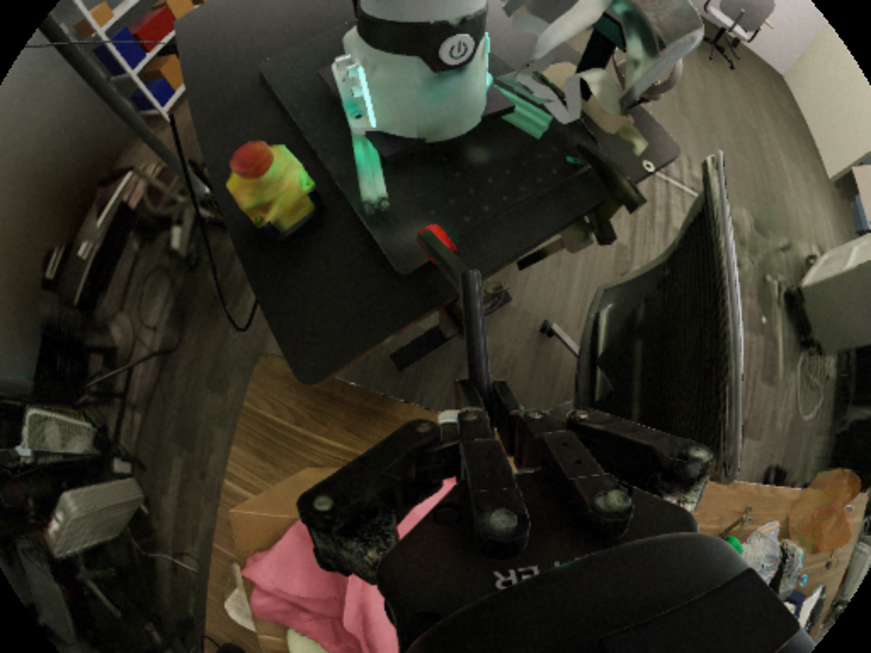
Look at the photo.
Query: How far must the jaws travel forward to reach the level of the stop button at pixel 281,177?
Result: 6.2 in
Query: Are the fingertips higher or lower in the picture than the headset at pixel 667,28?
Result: lower
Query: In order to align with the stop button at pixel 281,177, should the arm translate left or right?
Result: left
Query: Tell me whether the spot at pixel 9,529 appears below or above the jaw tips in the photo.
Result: below
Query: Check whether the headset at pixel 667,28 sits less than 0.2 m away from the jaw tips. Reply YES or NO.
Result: NO
